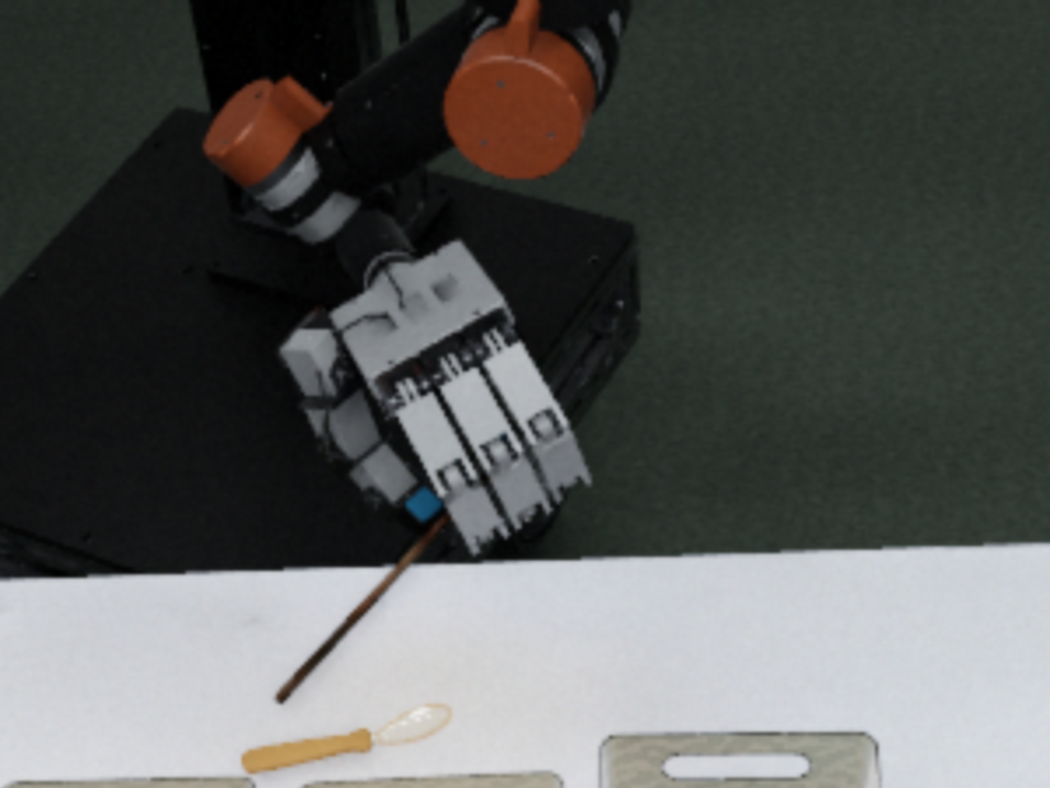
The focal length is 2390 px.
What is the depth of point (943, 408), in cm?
254.2
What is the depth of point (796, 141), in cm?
285.8
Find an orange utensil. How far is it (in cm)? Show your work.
Location: (260, 758)
Edges: (245, 767), (450, 715)
Size in the image = √((450 - 245)² + (767 - 715)²) = 211 px
True size ≈ 13.0 cm
Depth = focal length × true size / size in the image = 2390 × 13.0 / 211 = 147.3 cm
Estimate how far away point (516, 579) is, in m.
1.55
